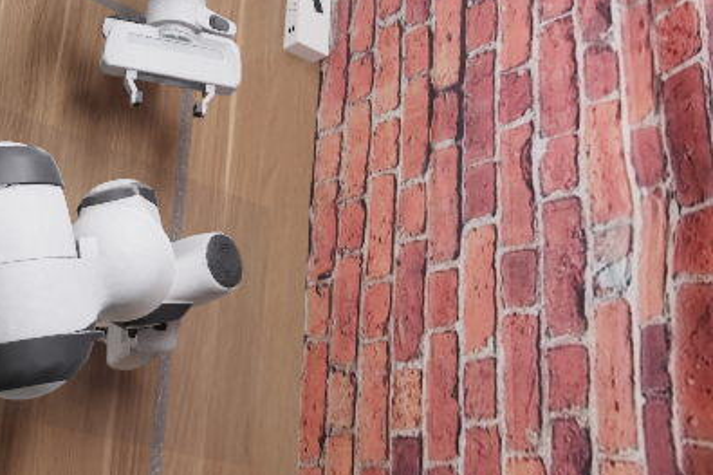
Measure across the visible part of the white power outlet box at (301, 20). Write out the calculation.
Physical size ≈ 8.7 cm
Edges: (285, 19), (330, 22)
Size in the image = √((330 − 285)² + (22 − 19)²) = 45 px
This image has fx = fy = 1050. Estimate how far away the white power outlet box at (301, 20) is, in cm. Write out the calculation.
Distance = focal length × physical size / size in the image = 1050 × 8.7 / 45 = 203.0 cm
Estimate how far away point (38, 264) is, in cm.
86.7
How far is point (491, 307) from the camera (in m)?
1.489
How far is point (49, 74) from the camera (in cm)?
162.4
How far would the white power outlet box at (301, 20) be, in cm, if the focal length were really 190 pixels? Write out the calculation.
Distance = focal length × physical size / size in the image = 190 × 8.7 / 45 = 36.7 cm
